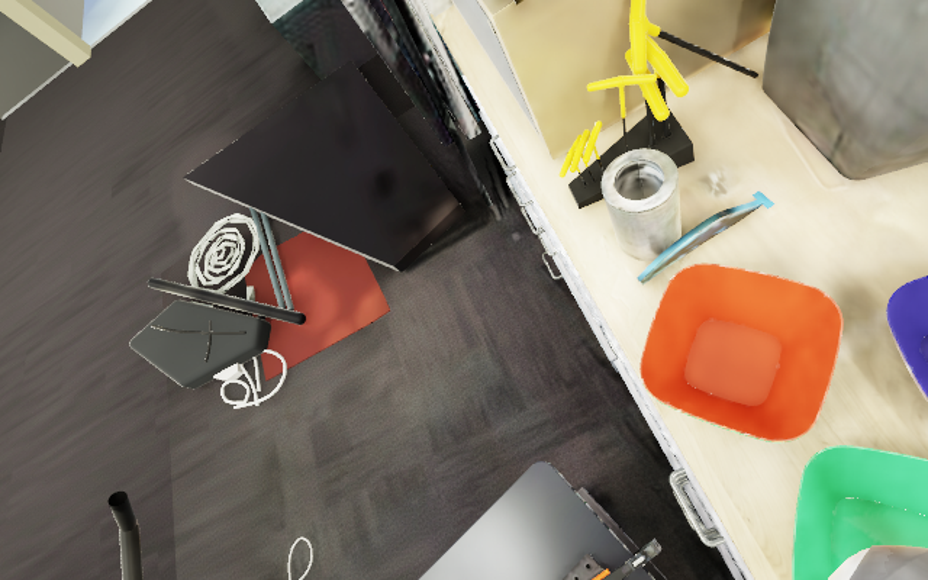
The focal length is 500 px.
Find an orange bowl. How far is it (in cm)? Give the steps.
Pixel: (725, 331)
Endpoints: (718, 426), (765, 274)
Apparent size = √((765 - 718)² + (426 - 274)²) = 159 px
Real size ≈ 19.6 cm
Depth = focal length · real size / apparent size = 500 · 19.6 / 159 = 61.6 cm
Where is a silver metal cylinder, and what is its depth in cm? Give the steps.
Pixel: (640, 179)
Endpoints: (606, 207), (679, 203)
Apparent size = √((679 - 606)² + (207 - 203)²) = 73 px
Real size ≈ 9.6 cm
Depth = focal length · real size / apparent size = 500 · 9.6 / 73 = 65.8 cm
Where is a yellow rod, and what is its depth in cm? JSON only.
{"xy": [657, 102], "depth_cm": 65.4}
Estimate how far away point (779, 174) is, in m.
0.74
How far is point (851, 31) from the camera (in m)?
0.58
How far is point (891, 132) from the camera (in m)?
0.58
